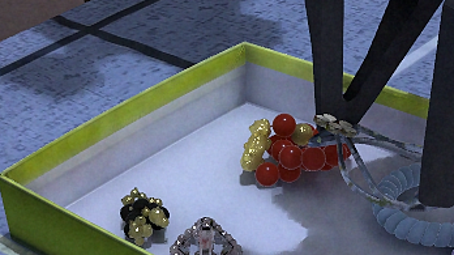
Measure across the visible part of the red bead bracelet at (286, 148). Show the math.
True size ≈ 2.9 cm
Edges: (278, 115), (295, 180)
Size in pixels = √((295 − 278)² + (180 − 115)²) = 67 px
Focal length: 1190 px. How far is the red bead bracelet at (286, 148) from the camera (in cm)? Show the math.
Distance from the camera = focal length × true size ÷ size in pixels = 1190 × 2.9 ÷ 67 = 51.5 cm
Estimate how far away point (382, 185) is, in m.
0.49
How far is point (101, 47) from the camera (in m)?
0.64
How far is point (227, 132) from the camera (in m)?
0.55
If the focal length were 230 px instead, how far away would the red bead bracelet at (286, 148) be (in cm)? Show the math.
Distance from the camera = focal length × true size ÷ size in pixels = 230 × 2.9 ÷ 67 = 10.0 cm
